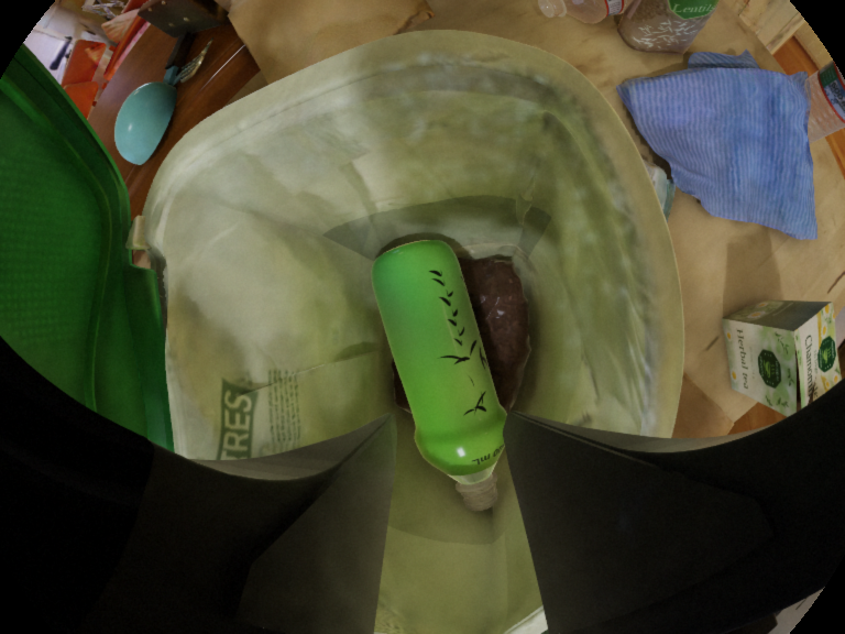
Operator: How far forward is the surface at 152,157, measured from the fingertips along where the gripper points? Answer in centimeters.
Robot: 19.0 centimeters
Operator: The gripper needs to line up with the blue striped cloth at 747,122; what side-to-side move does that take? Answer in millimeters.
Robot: 312 millimeters to the right
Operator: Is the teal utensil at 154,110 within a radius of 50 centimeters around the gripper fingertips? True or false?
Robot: True
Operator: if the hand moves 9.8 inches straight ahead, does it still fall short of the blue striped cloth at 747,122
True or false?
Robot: False
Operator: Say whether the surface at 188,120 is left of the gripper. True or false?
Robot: True
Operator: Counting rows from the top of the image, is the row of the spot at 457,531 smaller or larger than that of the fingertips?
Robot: Larger
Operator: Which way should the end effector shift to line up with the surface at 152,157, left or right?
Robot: Left
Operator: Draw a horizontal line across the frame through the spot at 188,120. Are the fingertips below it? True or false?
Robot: True
